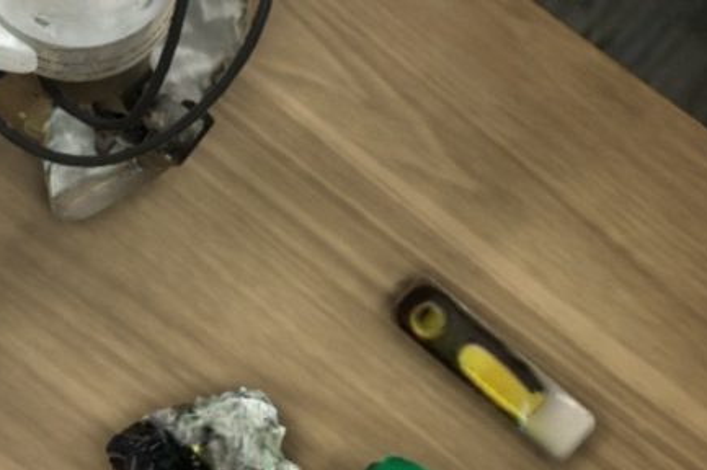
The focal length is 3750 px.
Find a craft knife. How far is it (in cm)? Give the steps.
Position in the image: (482, 356)
Opposite edges: (403, 293), (580, 443)
Span in the image = sqrt((580 - 403)^2 + (443 - 293)^2) = 232 px
Real span: about 10.6 cm
Distance from the camera = focal length * real span / span in the image = 3750 * 10.6 / 232 = 171.3 cm
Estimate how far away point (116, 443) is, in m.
1.68
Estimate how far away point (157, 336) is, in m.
1.72
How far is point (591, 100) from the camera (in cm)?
174.9
